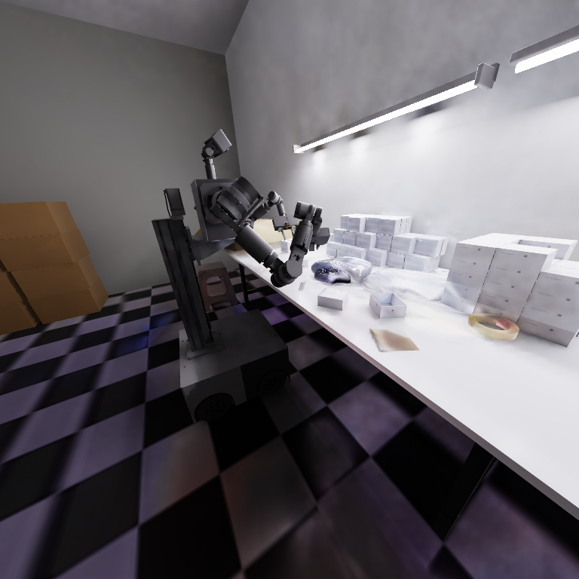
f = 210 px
- How far does the box located at (527,261) lie from the point of view of this shot?
- 21.4 inches
- What's the distance to the yellow tape roll located at (503,335) from the camera position?
- 21.7 inches
- The brown stool located at (212,268) or the point at (228,319), farther from camera?
- The brown stool located at (212,268)
- Say the depth of the point at (428,286).
- 31.1 inches
